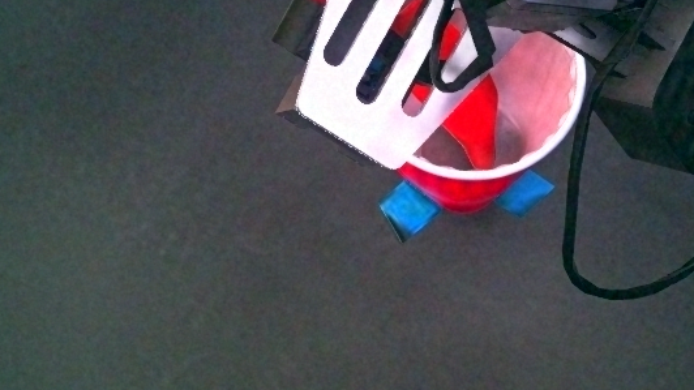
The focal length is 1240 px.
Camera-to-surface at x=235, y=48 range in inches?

26.0 inches

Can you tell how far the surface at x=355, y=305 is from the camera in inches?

24.3 inches

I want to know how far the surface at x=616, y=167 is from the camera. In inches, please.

25.1 inches

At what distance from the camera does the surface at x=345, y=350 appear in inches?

24.1 inches

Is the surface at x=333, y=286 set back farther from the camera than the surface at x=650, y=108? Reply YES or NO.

YES

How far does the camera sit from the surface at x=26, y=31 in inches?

26.1 inches

